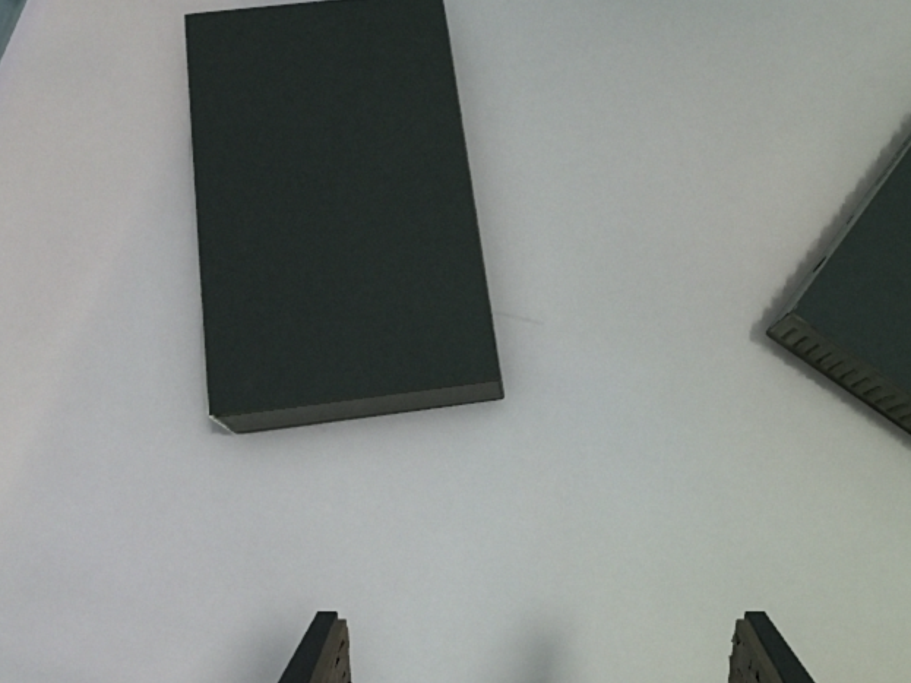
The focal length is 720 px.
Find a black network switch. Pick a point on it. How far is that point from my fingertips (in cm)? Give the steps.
Where the fingertips would meet: pixel (540, 667), depth ~ 15.1 cm
Black network switch: pixel (370, 136), depth ~ 25.9 cm
Forward = object depth - fingertip depth = 25.9 - 15.1 = 10.8 cm
Right of the fingertips ~ -5.6 cm
Down from the fingertips ~ -15.6 cm
Straight-line distance = sqrt(forward**2 + right**2 + down**2) = sqrt(10.8**2 + (-5.6)**2 + (-15.6)**2) = 19.8 cm
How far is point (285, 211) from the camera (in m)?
0.252
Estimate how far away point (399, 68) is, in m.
0.266
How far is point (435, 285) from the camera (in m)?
0.247
